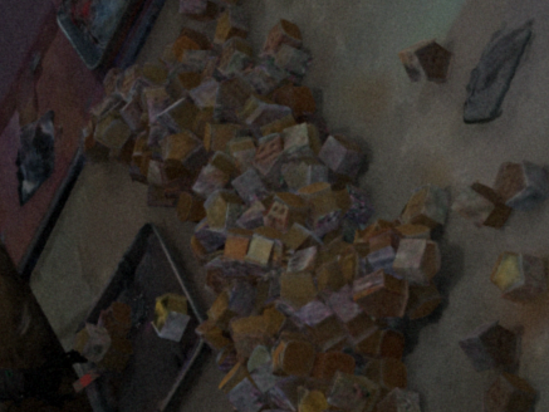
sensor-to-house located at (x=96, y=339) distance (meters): 3.99
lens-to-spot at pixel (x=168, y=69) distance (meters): 4.11
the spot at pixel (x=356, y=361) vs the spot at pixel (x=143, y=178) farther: spot at pixel (x=143, y=178)
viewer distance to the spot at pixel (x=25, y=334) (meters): 4.46
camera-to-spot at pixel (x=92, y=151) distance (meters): 4.34
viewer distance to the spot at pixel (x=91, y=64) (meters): 4.43
